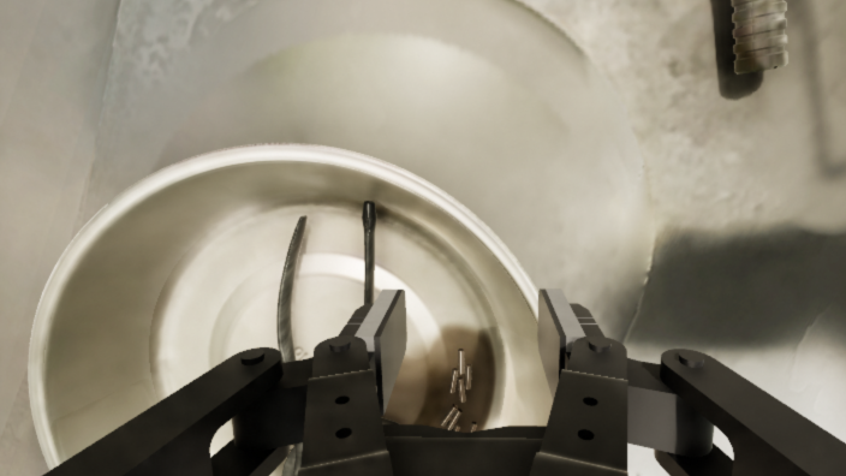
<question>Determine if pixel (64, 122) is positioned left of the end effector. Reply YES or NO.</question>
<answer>YES</answer>
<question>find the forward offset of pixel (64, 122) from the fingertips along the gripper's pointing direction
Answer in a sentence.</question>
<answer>The axial distance from the jaws to pixel (64, 122) is 8.8 centimeters.</answer>
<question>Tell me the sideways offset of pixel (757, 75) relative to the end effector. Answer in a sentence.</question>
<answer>Seen from the wrist camera, pixel (757, 75) is offset from the fingertips by 13.2 centimeters to the right.</answer>
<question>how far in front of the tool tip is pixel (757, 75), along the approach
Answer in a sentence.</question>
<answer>Along the gripper's pointing direction, pixel (757, 75) lies ahead of the fingertips by 9.0 centimeters.</answer>
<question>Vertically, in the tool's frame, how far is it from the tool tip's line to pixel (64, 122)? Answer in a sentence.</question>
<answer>To line the gripper up with pixel (64, 122) in its own frame, it must move 6.3 centimeters up.</answer>
